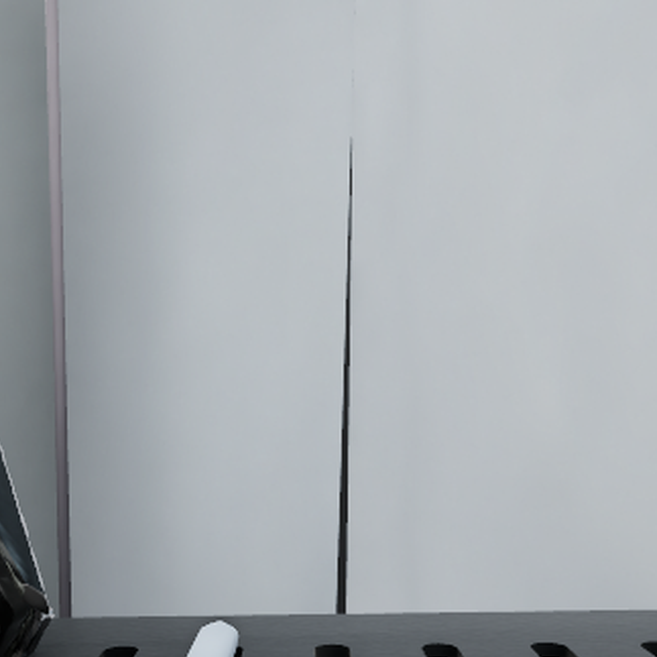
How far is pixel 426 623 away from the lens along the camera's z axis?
0.086 meters

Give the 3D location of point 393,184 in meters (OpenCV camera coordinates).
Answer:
(0.091, -0.201, 1.251)

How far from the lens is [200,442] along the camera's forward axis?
4.504ft

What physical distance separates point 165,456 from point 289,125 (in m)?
0.564

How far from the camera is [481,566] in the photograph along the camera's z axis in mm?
1049

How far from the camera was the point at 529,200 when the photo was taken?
1030 mm

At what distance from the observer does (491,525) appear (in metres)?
1.040

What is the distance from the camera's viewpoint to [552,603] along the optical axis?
0.951 metres

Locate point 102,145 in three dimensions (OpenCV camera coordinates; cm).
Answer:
(-38.6, -30.7, 148.9)

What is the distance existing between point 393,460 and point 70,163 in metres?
0.777

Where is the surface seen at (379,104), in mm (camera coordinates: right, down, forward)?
(72, -320, 1292)

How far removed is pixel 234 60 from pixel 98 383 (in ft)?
1.879

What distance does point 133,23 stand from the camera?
1491mm

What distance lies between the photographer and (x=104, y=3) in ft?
4.969

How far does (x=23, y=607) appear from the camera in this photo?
0.235 feet
